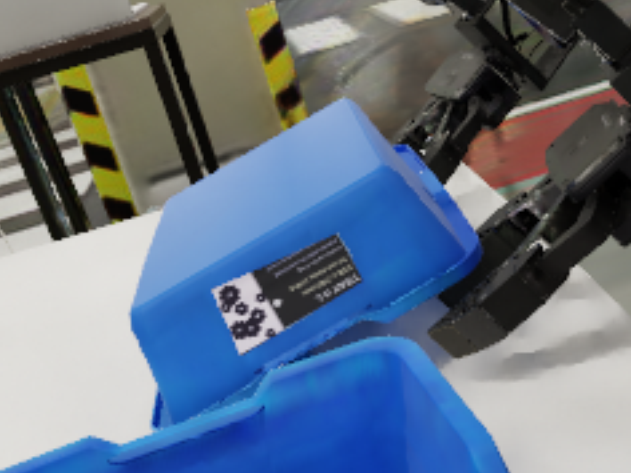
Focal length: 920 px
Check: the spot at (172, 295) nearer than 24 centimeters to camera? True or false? false
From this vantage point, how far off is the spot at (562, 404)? 50.1 centimeters
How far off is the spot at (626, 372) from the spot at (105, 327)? 46.5 centimeters
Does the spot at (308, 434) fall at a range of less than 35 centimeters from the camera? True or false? false
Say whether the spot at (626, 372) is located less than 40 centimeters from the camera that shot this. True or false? false
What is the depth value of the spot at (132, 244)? 102.3 centimeters
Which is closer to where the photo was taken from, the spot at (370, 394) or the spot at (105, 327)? the spot at (370, 394)
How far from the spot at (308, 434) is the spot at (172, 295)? 15.4 centimeters
